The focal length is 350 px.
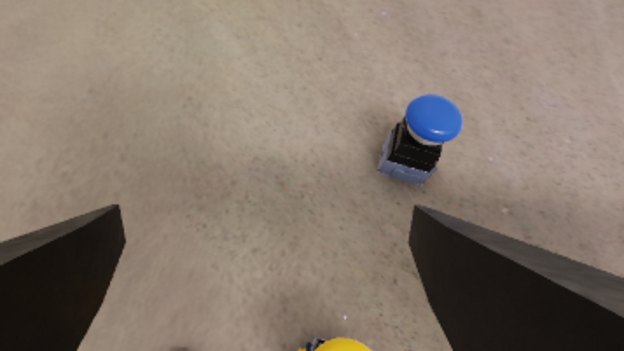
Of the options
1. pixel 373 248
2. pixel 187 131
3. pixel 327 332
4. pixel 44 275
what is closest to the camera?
pixel 44 275

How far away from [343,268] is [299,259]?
1.30 inches

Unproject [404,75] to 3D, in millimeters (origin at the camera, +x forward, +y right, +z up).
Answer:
(375, 87, 100)

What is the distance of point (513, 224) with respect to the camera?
308 mm

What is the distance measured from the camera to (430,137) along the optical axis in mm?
256

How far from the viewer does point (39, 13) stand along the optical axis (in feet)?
1.128

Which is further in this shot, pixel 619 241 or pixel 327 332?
pixel 619 241

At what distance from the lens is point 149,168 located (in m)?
0.279

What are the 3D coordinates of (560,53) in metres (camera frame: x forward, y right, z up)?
(0.426, 0.263, 0.133)

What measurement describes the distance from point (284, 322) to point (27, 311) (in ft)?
0.685

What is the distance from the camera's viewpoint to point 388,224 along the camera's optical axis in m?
0.290

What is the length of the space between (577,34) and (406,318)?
399mm

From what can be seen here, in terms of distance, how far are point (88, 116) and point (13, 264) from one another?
30.1 centimetres

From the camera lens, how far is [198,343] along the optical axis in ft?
0.735

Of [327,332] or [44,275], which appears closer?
[44,275]

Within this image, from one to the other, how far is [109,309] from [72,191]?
0.101 meters

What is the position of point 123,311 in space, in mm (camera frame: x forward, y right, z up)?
(225, -131, -93)

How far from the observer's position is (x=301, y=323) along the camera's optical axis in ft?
0.793

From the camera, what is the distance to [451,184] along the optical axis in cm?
31.8

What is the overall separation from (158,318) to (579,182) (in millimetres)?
365

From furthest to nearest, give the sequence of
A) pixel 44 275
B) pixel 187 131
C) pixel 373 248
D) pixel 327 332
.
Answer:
pixel 187 131 → pixel 373 248 → pixel 327 332 → pixel 44 275

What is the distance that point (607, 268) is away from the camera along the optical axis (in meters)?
0.302

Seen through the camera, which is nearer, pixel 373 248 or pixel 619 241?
pixel 373 248
